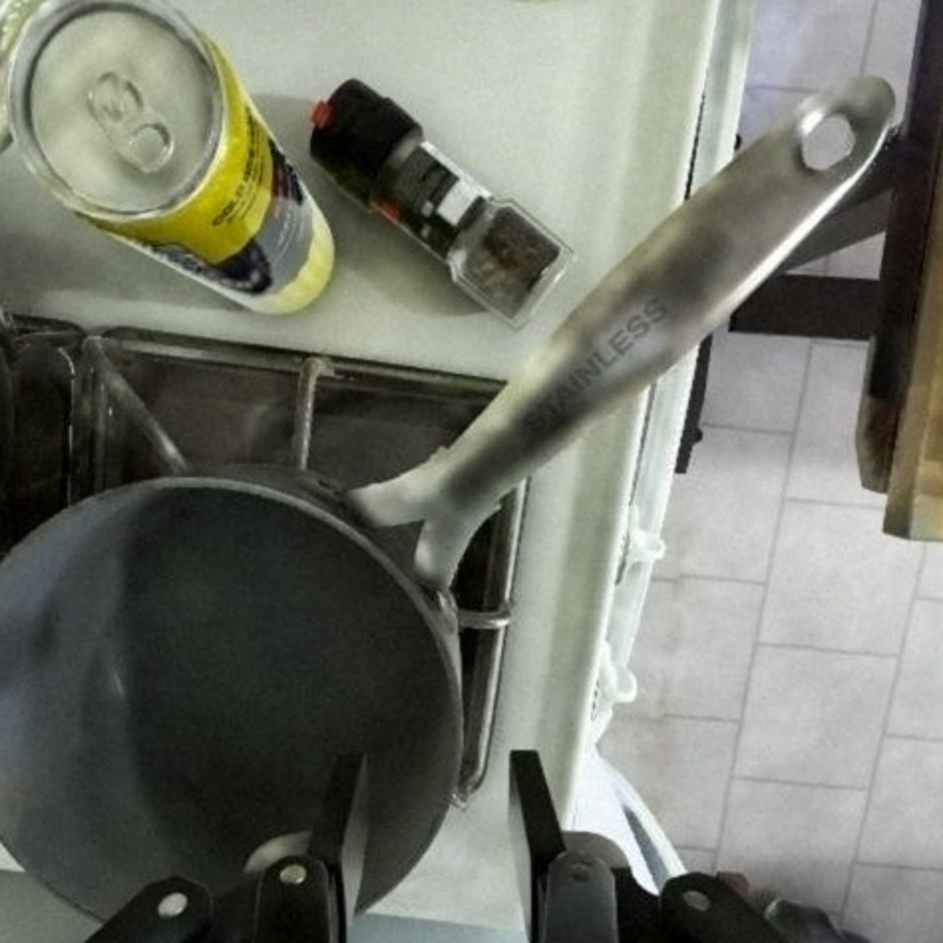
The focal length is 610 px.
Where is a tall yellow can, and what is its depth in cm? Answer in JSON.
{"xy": [164, 166], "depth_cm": 15.1}
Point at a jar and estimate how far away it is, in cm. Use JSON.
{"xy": [534, 255], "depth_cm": 25.0}
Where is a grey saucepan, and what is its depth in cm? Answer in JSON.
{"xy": [217, 715], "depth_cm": 28.3}
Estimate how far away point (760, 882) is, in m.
1.356
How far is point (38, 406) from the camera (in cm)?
32.3
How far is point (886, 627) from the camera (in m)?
1.263
